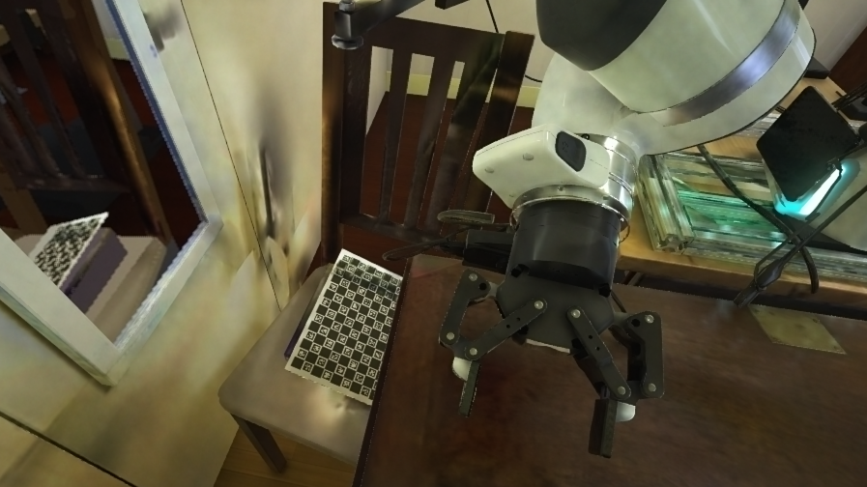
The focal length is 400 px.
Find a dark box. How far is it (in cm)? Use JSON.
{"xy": [294, 338], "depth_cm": 73.2}
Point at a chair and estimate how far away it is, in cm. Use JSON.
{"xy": [297, 405], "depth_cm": 71.4}
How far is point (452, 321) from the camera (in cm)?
29.2
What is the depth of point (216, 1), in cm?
75.0
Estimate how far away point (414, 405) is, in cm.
37.7
